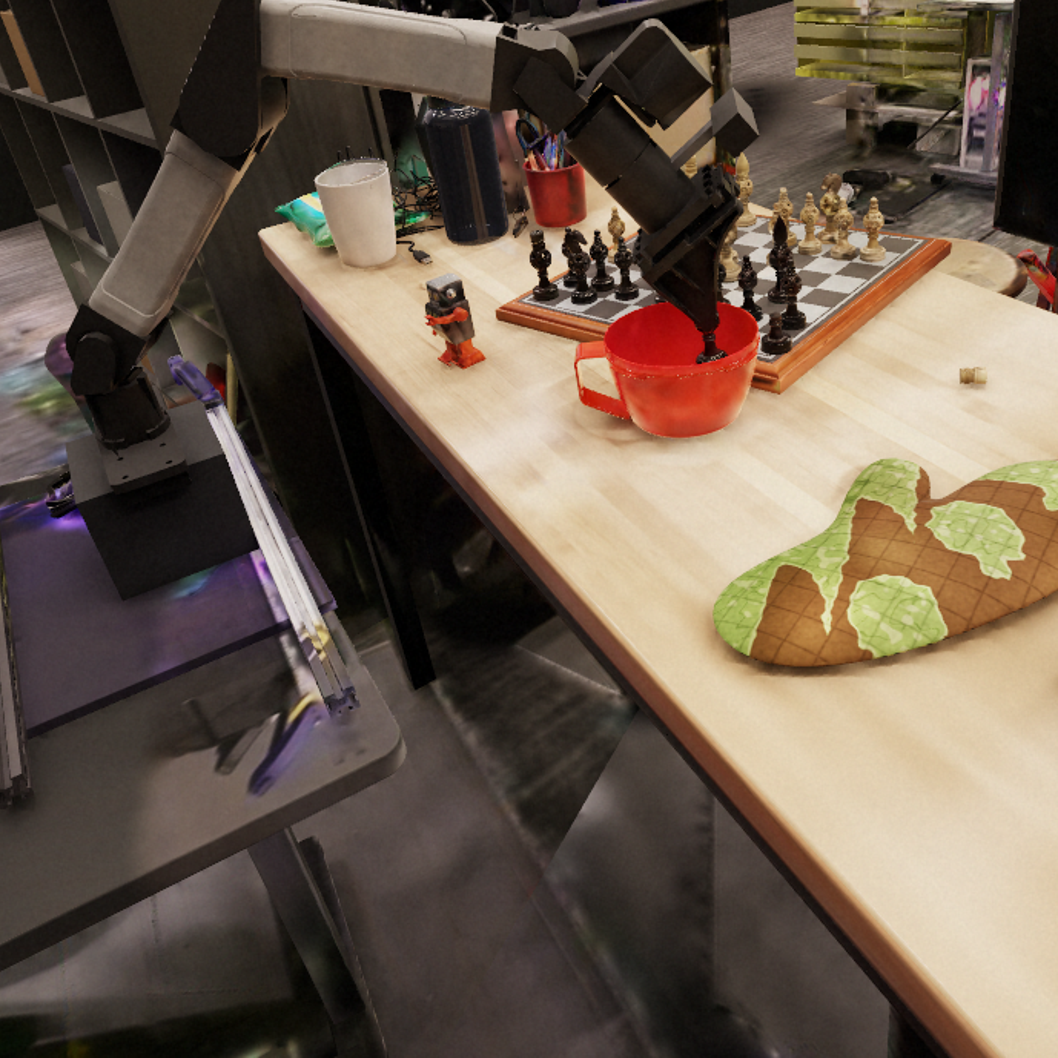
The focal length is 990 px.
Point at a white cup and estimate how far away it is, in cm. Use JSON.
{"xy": [358, 195], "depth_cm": 129.2}
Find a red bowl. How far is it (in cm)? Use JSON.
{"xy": [682, 387], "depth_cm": 83.8}
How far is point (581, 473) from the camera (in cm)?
86.1
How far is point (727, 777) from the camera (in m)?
0.596
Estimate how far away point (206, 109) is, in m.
0.776
